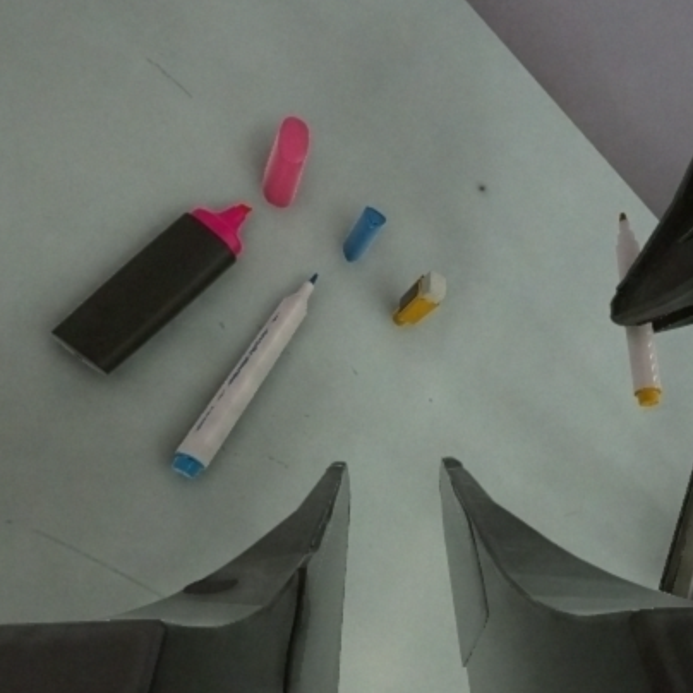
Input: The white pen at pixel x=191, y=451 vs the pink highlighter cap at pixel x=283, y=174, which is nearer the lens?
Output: The white pen.
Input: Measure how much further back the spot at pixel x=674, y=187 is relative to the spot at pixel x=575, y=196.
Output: 7.7 centimeters.
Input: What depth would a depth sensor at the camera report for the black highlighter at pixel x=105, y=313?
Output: 19.1 centimeters.
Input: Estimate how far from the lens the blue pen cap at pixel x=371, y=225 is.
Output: 23.3 centimeters.
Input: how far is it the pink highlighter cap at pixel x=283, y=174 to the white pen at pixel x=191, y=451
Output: 13.3 centimeters.
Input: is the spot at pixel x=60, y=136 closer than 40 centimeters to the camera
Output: Yes.
